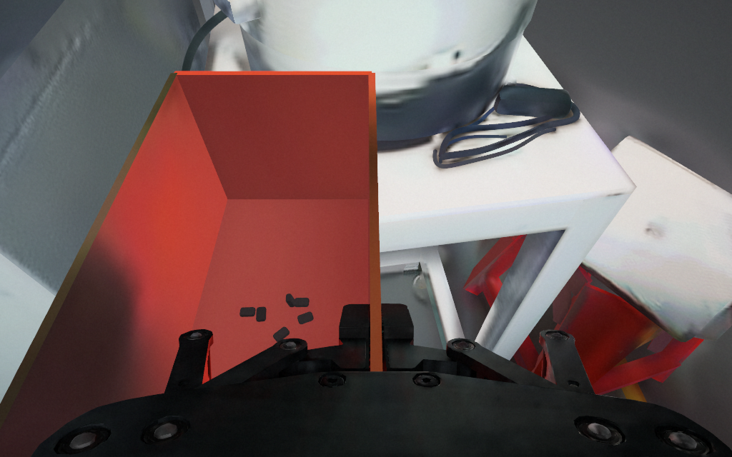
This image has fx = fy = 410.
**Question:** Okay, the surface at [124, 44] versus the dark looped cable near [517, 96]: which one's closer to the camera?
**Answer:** The dark looped cable near [517, 96] is nearer.

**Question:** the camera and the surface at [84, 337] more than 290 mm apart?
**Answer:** Nope

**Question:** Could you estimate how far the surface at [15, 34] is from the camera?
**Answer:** Estimated at 35.1 cm.

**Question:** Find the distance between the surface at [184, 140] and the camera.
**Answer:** The surface at [184, 140] sits about 18.6 cm away.

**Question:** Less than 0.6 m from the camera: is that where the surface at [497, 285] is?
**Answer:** Nope

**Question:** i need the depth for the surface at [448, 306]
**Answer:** It's about 87.7 cm away.

